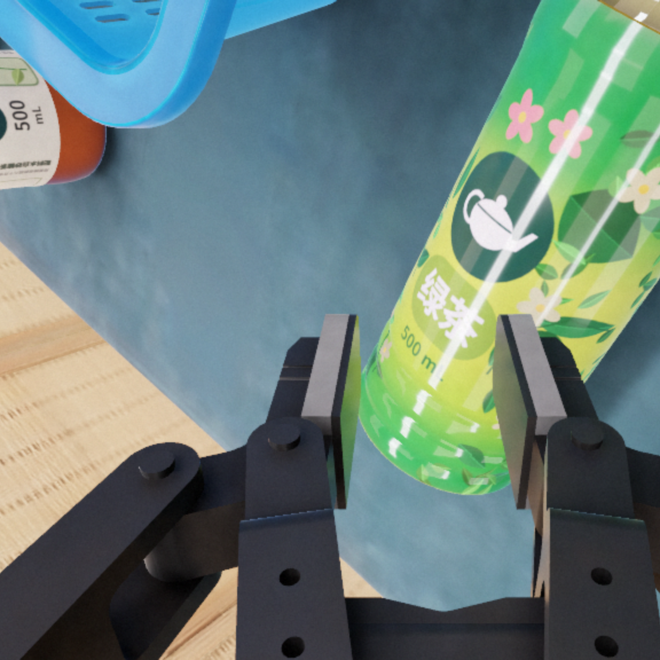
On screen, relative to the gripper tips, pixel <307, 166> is higher.
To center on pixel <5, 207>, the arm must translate left.
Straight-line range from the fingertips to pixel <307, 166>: 169 mm.
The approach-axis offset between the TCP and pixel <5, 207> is 295 mm.
